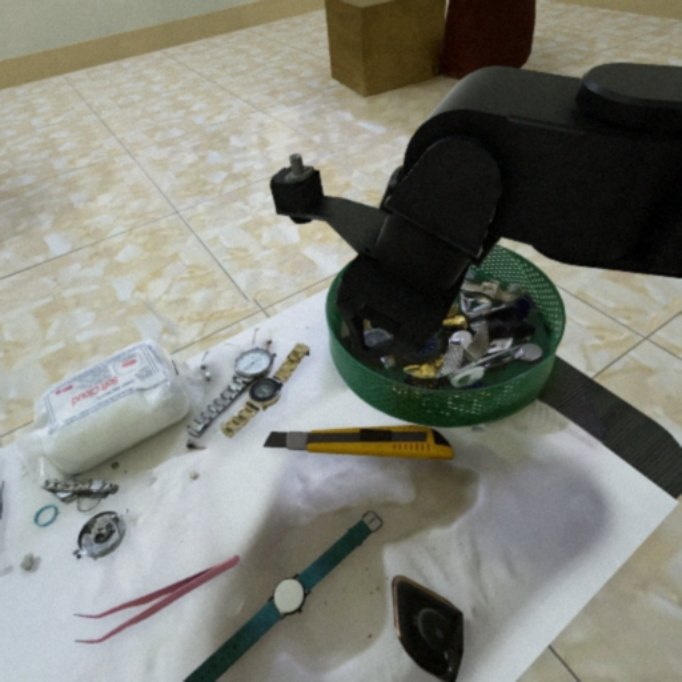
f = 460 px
What's the length of the vector from the gold bracelet watch at (x=264, y=397) to the teal strap wristwatch at (x=289, y=602)? No need to be exact.
=> 7in.
Depth check: which is nearer the camera, the cotton pack at (x=116, y=401) or the pink tweezers at (x=208, y=576)?
=> The pink tweezers.
In this photo, does the teal strap wristwatch at (x=289, y=602) lie less than 9.5in from the point the shot was taken from?
=> No.
The surface at (x=432, y=275) vs the gold bracelet watch at (x=264, y=397), which is nearer the lens?
=> The surface at (x=432, y=275).
I need to know if the silver bracelet watch at (x=253, y=358) is closer than 40in to the camera.
=> Yes.
Which is nearer to us in this shot, the yellow utility knife at (x=421, y=438) or the surface at (x=524, y=233)?
=> The surface at (x=524, y=233).
